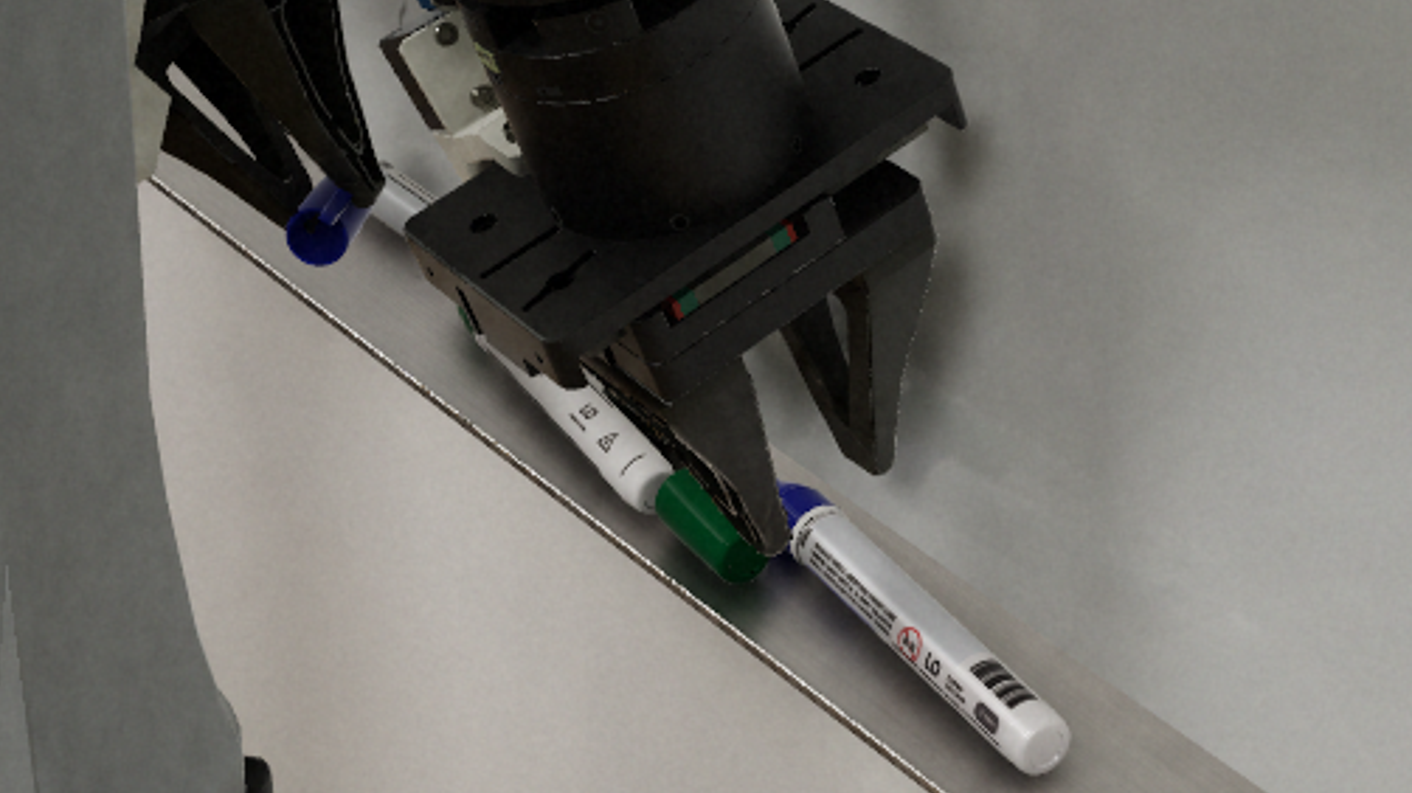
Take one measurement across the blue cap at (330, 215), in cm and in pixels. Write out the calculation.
Physical size ≈ 2.2 cm
Edges: (301, 258), (348, 192)
Size in the image = sqrt((348 - 301)^2 + (258 - 192)^2) = 81 px
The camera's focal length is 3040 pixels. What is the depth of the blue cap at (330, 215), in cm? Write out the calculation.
Depth = focal length * physical size / size in the image = 3040 * 2.2 / 81 = 82.6 cm
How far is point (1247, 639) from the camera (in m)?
0.638
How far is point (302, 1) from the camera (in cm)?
79.8
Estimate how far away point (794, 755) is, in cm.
85.4
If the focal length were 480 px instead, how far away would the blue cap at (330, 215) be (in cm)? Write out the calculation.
Depth = focal length * physical size / size in the image = 480 * 2.2 / 81 = 13.0 cm
